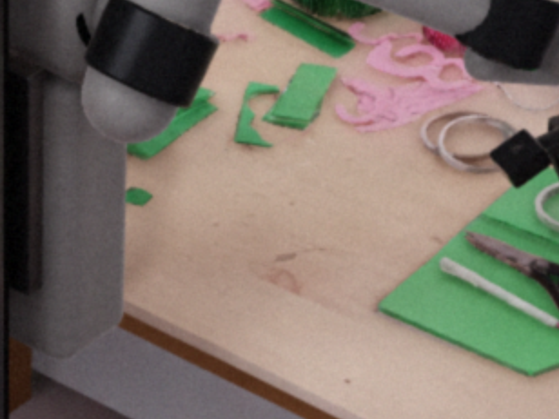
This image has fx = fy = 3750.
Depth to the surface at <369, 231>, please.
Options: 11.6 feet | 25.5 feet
11.6 feet
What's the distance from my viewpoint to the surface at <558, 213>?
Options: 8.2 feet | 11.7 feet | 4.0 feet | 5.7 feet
11.7 feet
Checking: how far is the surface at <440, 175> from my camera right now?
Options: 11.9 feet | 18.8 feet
11.9 feet
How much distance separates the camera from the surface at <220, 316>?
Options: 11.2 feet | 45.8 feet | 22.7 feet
11.2 feet
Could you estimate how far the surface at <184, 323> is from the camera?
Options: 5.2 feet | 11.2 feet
11.2 feet
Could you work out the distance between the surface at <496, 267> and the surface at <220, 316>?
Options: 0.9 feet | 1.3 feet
0.9 feet
